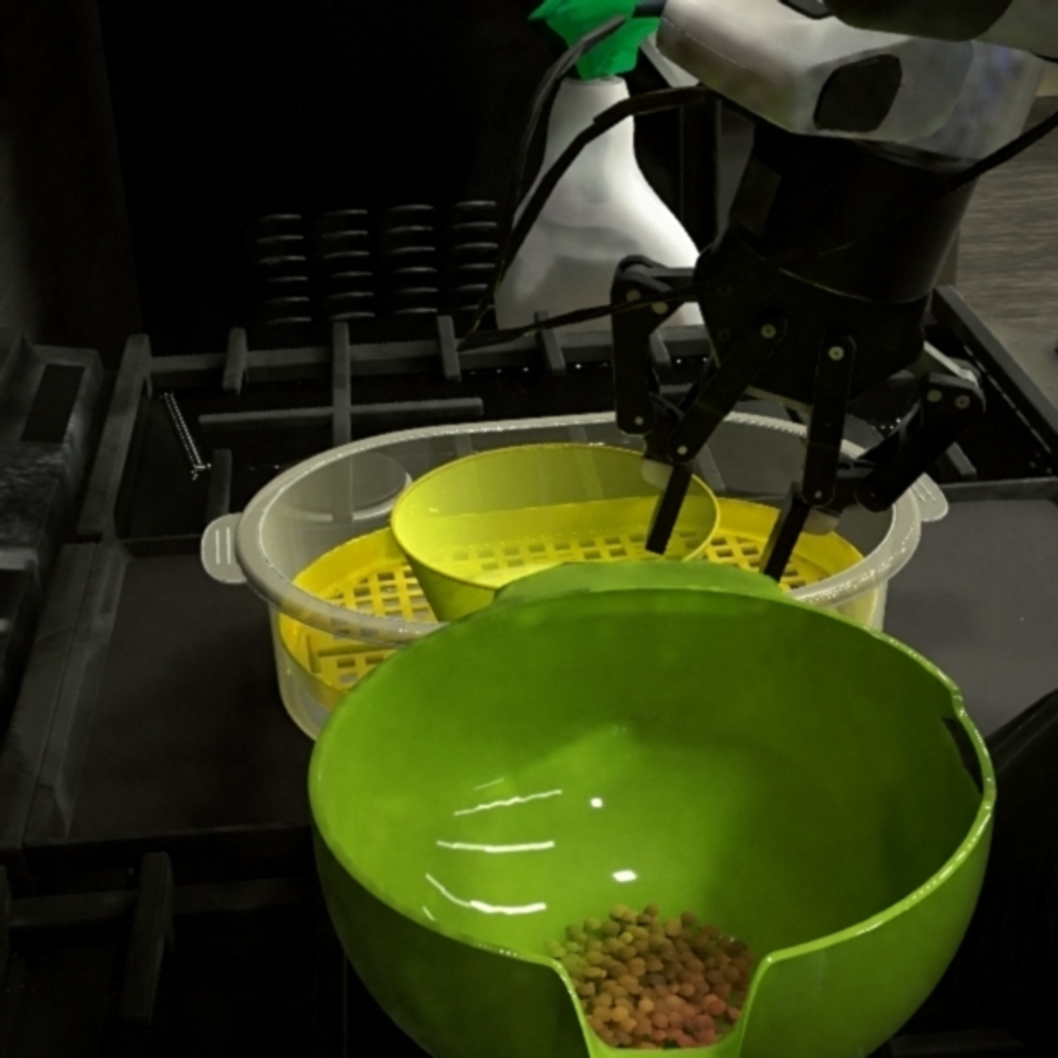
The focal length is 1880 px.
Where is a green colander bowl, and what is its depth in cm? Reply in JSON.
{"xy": [460, 852], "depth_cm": 58.0}
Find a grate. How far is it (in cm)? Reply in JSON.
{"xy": [314, 361], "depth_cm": 105.7}
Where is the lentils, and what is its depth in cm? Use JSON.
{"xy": [638, 1009], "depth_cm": 53.7}
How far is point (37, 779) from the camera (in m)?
0.67
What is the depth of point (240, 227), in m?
1.17
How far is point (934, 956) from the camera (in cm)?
46.3
